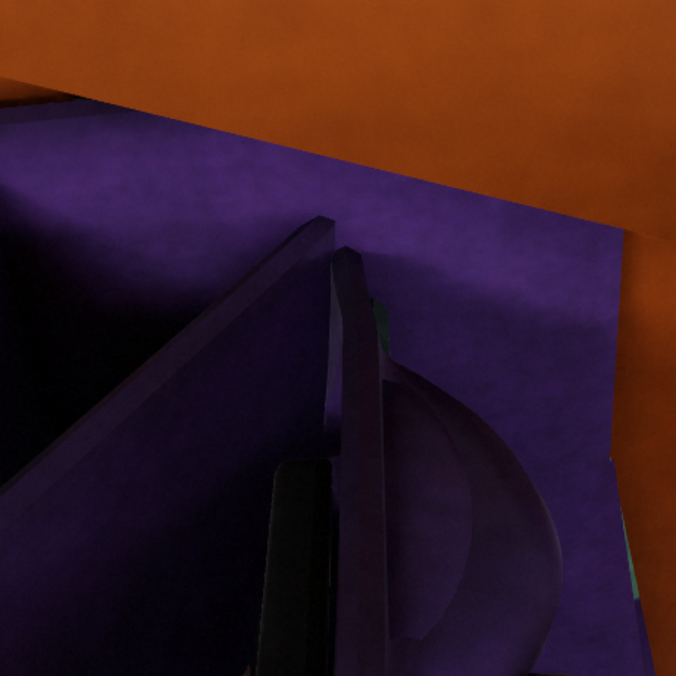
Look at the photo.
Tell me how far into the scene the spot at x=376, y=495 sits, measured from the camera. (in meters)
I'd estimate 0.097 meters.
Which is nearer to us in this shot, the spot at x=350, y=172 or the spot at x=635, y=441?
Should be the spot at x=350, y=172.
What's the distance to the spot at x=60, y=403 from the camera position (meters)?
0.152 meters or so.
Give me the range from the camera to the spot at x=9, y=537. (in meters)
Maybe 0.095 meters.
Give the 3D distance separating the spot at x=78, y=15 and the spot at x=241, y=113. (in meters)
The distance is about 0.013 meters.
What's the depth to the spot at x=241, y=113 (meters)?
I'd say 0.076 meters.
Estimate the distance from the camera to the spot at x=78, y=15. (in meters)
About 0.072 meters from the camera.
